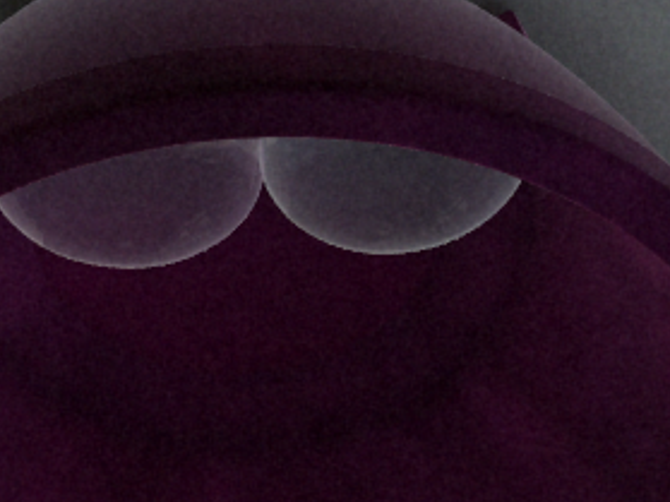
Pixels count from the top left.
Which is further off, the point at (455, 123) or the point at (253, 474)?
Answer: Looks like the point at (253, 474).
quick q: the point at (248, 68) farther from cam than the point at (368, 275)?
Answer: No
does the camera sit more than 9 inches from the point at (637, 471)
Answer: No
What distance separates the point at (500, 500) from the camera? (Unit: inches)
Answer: 4.3 inches.
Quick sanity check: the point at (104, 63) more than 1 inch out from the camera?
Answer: Yes
